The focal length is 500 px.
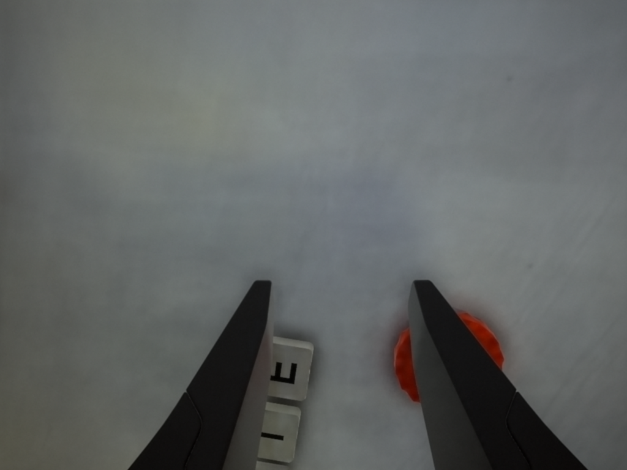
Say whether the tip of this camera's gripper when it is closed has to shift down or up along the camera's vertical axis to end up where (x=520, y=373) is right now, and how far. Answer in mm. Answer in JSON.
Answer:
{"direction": "down", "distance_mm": 29}

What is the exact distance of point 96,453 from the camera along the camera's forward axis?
0.585 feet

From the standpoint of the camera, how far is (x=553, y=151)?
0.448 feet

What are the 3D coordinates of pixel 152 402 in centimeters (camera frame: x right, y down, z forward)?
(-5.5, 5.7, 17.0)

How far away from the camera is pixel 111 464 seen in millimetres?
179

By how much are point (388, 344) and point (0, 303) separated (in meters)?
0.13

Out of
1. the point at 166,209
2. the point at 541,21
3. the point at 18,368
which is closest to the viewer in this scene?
the point at 541,21

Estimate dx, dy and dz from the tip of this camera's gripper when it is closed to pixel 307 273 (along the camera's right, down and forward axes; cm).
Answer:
(-0.9, -0.3, 3.1)

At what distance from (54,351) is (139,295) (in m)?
0.04

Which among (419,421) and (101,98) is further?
(419,421)

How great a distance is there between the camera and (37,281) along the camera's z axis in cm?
16.0

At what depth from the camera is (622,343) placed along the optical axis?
0.496 ft

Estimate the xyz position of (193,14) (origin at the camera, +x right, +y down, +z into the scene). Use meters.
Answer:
(-0.032, -0.058, 0.133)

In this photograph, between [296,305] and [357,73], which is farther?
[296,305]

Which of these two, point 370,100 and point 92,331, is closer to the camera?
point 370,100

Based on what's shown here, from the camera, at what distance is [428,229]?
0.477 feet

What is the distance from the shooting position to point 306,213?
147 millimetres

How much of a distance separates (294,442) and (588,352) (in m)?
0.10

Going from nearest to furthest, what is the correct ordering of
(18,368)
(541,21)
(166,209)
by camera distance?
(541,21)
(166,209)
(18,368)

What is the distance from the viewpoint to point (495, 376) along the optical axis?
0.302ft

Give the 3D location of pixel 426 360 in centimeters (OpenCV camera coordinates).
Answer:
(2.4, 2.7, 10.6)

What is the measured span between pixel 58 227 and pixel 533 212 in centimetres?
14.1

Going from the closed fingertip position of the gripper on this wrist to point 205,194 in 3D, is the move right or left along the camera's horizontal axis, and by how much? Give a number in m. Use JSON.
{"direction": "left", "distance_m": 0.038}

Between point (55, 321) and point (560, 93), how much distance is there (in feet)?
0.54

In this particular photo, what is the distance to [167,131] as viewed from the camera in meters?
0.14

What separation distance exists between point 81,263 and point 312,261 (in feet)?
0.24

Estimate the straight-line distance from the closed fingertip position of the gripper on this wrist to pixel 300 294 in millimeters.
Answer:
35
